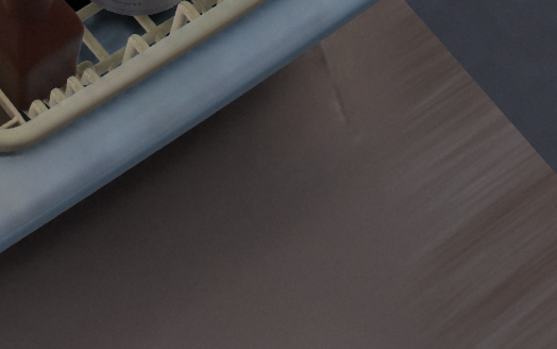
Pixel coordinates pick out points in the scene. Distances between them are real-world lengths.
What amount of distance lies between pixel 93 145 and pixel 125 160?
1.4 centimetres

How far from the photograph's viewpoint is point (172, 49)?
0.93 m

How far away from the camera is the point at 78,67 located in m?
0.96

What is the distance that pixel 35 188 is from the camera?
910mm

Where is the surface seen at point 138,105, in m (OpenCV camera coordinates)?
(-0.056, -0.028, 0.929)

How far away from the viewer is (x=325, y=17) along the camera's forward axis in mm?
956

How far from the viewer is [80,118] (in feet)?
3.03

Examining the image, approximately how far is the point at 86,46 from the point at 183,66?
7.4 cm

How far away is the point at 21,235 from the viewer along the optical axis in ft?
2.99

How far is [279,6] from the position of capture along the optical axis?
3.131 ft

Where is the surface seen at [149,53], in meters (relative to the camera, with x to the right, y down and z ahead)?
(-0.052, -0.049, 0.929)

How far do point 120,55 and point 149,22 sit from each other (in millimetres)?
20

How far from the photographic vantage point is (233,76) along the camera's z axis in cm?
94.0

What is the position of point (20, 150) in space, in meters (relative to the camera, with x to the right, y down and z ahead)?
(-0.102, -0.009, 0.915)

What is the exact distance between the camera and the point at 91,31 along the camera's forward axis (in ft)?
3.28
